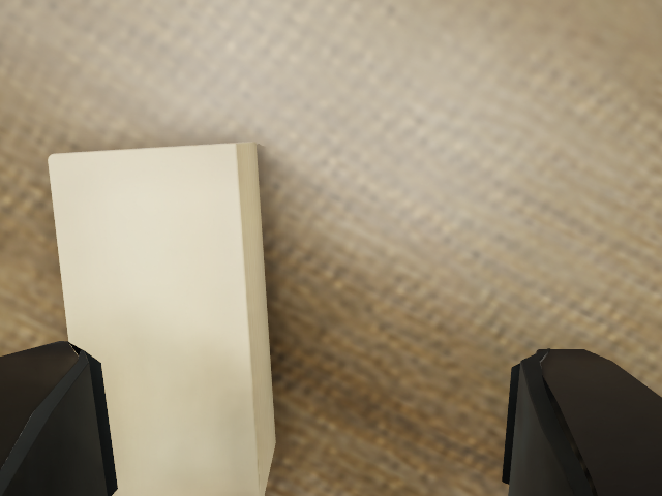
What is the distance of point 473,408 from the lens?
16.2 centimetres

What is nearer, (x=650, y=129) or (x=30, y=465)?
(x=30, y=465)

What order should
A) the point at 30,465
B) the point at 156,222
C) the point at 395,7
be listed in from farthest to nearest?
the point at 395,7 → the point at 156,222 → the point at 30,465

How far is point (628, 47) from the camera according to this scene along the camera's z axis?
15.1 cm

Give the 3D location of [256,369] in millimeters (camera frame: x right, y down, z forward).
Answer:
(-12, 20, 136)

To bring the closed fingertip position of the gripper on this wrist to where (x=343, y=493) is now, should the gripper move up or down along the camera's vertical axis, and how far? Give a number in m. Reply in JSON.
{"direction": "down", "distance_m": 0.027}

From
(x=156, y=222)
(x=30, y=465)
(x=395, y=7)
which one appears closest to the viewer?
(x=30, y=465)

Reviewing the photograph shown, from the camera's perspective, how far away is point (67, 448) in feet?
0.286

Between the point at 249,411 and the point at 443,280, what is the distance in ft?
0.158

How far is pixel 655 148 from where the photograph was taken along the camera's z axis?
0.505 ft

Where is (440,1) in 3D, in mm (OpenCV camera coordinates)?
(20, -46, 151)

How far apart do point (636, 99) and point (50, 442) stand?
0.121 metres

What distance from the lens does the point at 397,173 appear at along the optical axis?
0.156 metres

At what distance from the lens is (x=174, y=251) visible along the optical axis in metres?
0.128

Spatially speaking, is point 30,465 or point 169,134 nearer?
point 30,465

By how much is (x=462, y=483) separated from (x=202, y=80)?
9.4cm

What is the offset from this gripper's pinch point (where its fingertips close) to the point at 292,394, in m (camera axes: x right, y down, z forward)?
(-0.005, 0.006, 0.058)

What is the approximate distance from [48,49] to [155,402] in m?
0.070

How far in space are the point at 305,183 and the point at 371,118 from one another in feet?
0.058

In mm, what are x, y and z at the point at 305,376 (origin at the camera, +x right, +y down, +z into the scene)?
(-5, 25, 162)

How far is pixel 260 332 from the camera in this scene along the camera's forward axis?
145mm

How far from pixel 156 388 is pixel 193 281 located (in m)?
0.019

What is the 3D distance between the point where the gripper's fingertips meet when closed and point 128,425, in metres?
0.042

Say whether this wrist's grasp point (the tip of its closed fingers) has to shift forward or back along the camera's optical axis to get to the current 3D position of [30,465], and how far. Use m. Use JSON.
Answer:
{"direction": "back", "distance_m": 0.028}

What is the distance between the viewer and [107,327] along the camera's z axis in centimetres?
13.0

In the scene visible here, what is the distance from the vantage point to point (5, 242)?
0.159m
